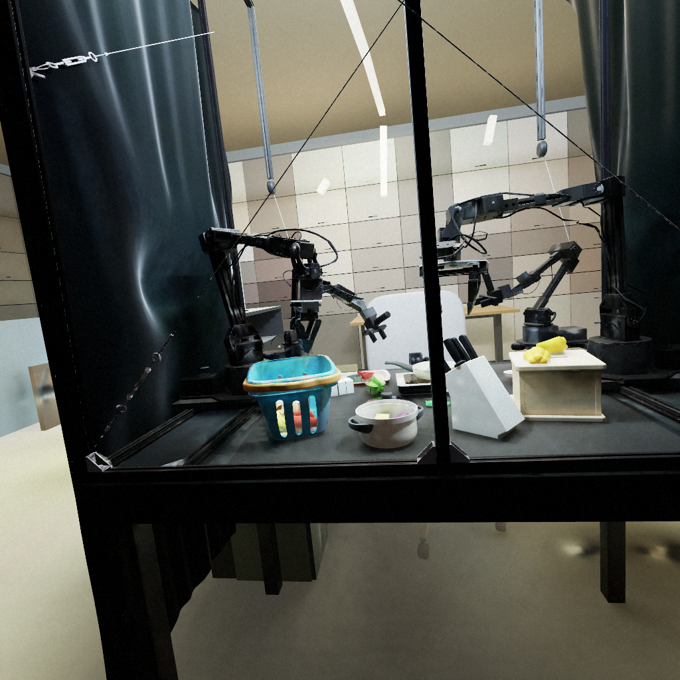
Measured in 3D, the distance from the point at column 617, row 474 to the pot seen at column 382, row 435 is 342 mm.
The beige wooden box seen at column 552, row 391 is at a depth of 730 mm.
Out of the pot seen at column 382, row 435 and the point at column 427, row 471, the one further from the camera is the pot seen at column 382, row 435.
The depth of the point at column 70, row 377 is 640 mm.
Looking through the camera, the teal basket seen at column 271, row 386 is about 704 mm away.
